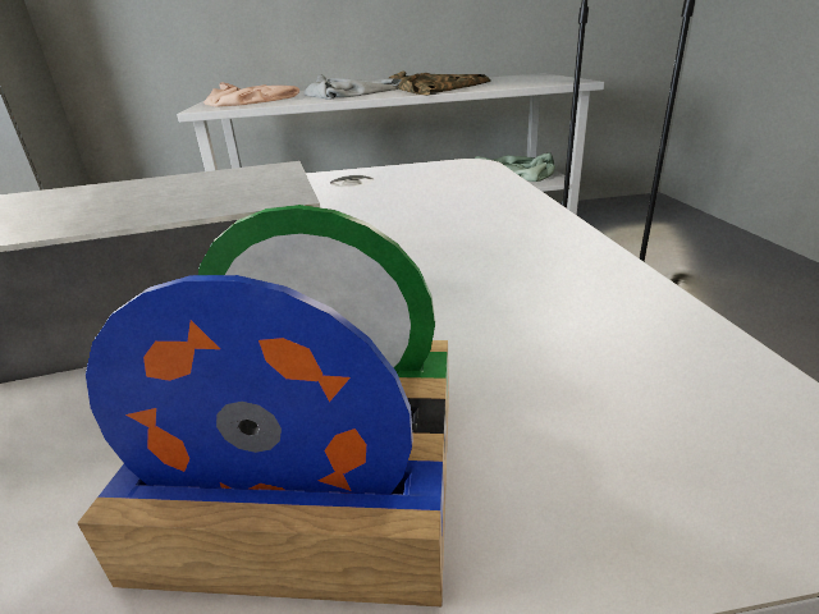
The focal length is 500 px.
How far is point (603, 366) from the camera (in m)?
0.320
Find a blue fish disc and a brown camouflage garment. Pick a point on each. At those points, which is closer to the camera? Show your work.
Blue fish disc: pixel (315, 374), depth ≈ 16.7 cm
Brown camouflage garment: pixel (411, 86), depth ≈ 189.6 cm
Depths: 16.7 < 189.6
Closer to the camera: blue fish disc
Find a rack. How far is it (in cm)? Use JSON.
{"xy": [132, 537], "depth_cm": 18.7}
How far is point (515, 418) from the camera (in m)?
0.281
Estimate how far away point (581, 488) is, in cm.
23.7
